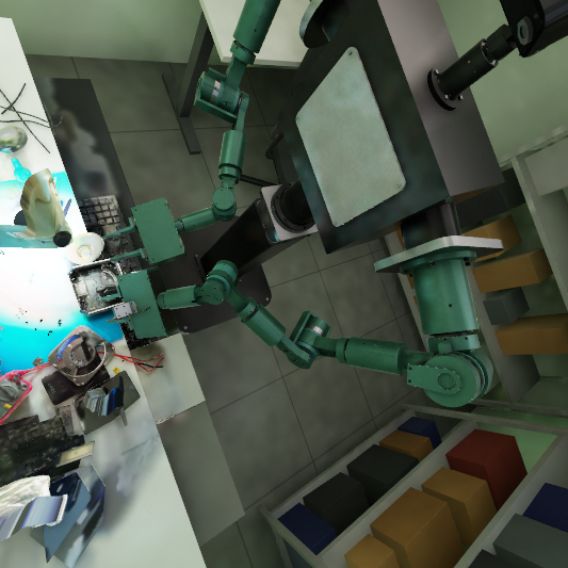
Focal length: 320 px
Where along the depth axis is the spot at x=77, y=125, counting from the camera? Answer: 41.7 inches
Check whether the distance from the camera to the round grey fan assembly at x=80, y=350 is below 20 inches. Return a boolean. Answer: false
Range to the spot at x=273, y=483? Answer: 68.5 inches
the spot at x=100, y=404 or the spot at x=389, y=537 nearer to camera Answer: the spot at x=100, y=404
